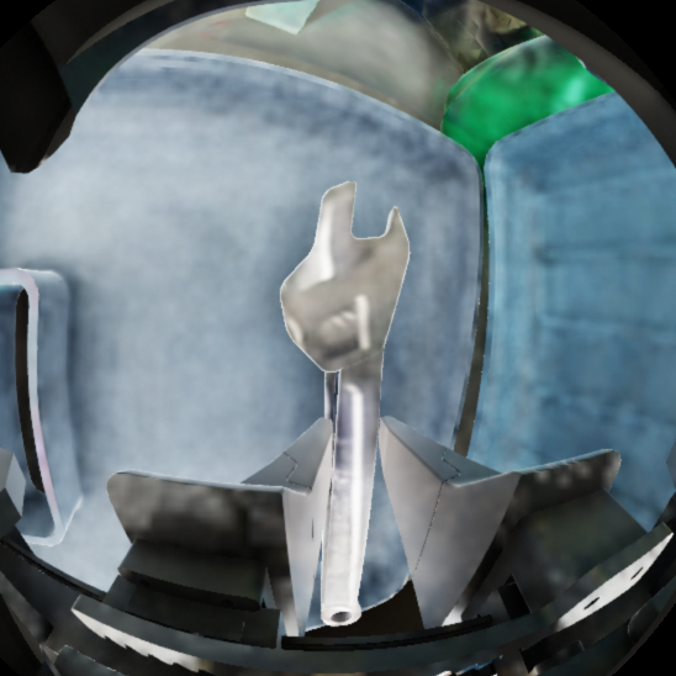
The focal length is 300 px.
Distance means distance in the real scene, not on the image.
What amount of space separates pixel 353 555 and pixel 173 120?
0.206 metres

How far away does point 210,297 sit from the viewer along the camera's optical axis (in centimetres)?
11.5

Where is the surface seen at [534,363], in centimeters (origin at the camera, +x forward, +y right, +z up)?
(13.4, 10.3, -1.2)

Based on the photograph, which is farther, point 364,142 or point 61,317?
point 364,142

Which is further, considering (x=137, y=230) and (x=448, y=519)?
(x=137, y=230)

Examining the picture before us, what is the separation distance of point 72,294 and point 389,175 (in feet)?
0.535

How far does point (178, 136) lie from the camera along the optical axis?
0.321 ft

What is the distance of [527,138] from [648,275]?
0.087 metres

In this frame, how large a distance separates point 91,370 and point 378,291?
0.114 m

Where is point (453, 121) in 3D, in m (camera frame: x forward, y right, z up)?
(0.158, 0.080, 0.146)

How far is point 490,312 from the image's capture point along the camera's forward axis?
13.8 cm

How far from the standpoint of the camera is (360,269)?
0.311ft

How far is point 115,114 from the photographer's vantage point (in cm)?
8.0

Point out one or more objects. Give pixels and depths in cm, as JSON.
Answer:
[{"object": "silver wrench", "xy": [354, 290], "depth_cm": 9.5}]

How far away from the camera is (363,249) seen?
94mm

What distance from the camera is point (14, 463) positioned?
25mm

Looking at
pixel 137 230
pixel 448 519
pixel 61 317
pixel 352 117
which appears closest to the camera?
pixel 448 519

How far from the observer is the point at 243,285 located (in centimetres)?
12.1
